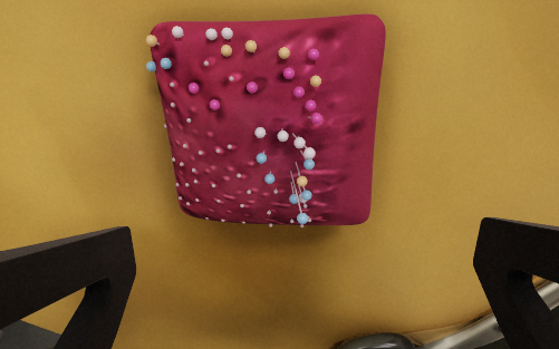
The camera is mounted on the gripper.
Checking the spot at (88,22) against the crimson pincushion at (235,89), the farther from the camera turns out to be the spot at (88,22).
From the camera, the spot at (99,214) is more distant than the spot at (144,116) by 1.2 in.
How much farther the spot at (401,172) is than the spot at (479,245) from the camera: 3.6 in.
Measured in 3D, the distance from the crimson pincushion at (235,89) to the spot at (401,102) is 3.1 in.
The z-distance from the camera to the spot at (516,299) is 3.3 in.
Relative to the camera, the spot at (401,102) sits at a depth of 6.6 in.
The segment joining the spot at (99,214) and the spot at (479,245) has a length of 7.0 in.
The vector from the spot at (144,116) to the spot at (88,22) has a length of 1.6 in.
